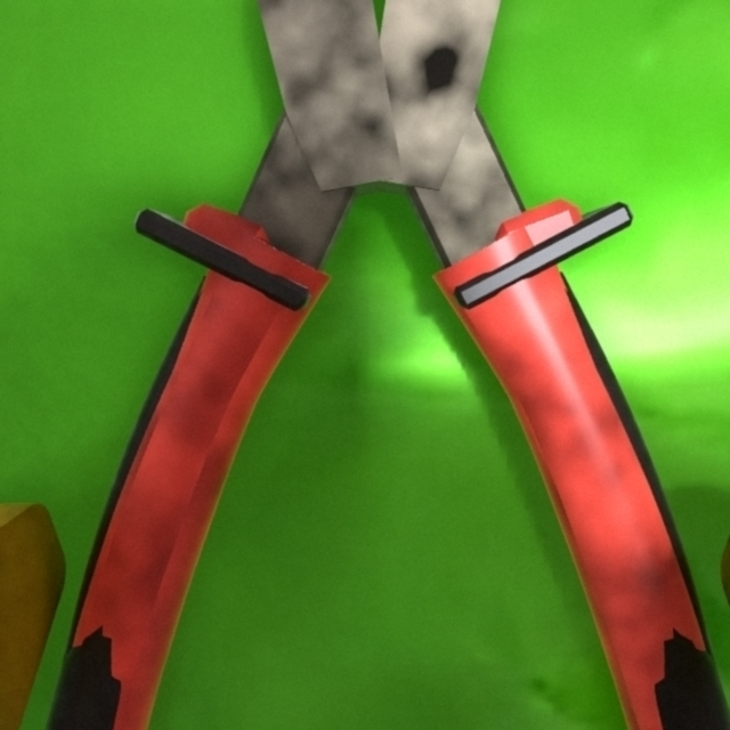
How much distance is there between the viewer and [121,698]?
0.094m

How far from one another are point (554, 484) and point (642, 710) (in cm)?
3.2

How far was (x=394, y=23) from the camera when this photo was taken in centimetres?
8.4

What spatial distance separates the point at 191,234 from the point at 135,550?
1.61 inches

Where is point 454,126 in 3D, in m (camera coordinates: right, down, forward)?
(0.011, -0.029, 0.085)

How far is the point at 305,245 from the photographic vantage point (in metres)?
0.088

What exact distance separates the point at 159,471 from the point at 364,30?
0.195 feet

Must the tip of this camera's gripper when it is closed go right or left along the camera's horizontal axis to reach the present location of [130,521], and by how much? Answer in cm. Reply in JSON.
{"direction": "left", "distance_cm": 3.3}

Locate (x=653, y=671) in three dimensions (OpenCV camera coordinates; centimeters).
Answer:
(3.7, 3.9, 9.1)

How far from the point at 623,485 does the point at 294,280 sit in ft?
0.158

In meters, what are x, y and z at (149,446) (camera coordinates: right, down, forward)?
(-0.027, 0.010, 0.090)

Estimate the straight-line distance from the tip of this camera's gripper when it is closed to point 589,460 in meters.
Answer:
0.028

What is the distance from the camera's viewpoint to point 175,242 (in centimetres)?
8.6

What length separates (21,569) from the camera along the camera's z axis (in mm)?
89

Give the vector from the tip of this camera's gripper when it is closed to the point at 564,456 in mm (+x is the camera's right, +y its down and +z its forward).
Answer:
(22, -11, -7)

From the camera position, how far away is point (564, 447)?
8.8cm

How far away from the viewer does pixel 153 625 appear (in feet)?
0.307

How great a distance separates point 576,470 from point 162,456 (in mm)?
52

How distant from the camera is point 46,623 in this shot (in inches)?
3.74

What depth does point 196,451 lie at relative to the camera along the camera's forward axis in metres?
0.090

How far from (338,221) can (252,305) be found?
1.5cm

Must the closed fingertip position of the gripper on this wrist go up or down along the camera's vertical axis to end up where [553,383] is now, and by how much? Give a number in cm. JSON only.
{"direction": "up", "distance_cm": 2.1}
